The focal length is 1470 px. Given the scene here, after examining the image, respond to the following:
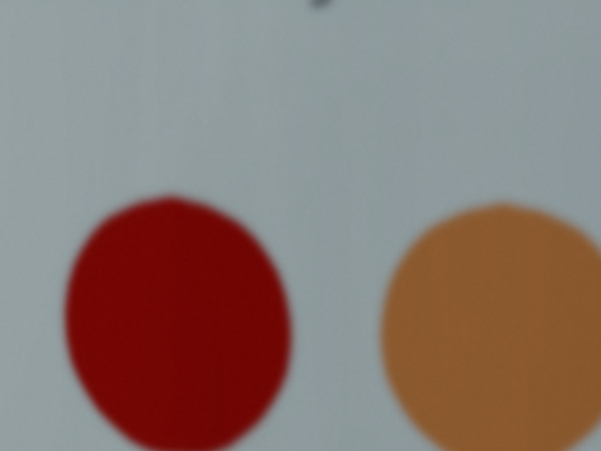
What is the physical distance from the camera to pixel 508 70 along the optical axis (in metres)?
0.043

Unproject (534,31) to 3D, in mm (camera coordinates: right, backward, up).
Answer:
(7, -43, 6)

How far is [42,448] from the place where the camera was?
0.046 meters

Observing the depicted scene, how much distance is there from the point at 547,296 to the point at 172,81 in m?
0.013

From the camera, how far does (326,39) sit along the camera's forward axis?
0.143 ft

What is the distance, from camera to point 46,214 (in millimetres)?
46

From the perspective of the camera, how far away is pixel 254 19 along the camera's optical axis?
0.044 metres

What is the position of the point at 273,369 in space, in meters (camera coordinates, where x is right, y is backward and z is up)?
(-0.001, -0.044, -0.004)

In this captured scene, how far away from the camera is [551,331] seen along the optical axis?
0.142 feet

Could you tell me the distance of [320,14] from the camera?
1.71 inches

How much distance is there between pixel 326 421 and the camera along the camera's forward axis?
4.4cm

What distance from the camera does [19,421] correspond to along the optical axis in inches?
1.82

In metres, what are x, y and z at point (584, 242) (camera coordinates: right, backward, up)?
(0.008, -0.043, 0.000)
